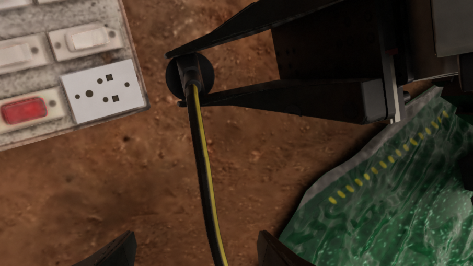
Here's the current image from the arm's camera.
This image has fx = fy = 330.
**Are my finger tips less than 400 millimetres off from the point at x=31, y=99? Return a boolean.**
true

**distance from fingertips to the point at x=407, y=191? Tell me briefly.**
Something like 428 millimetres.

